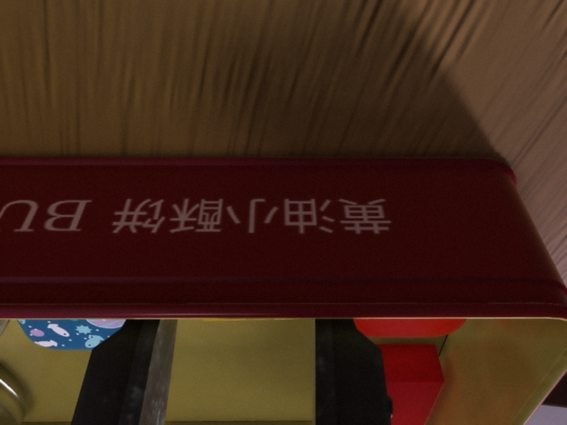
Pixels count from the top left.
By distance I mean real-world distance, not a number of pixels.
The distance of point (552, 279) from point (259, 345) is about 13 cm.
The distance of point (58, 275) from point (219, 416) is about 18 cm.
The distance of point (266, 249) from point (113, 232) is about 4 cm.
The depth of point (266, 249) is 13 cm.
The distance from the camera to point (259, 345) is 22 cm.
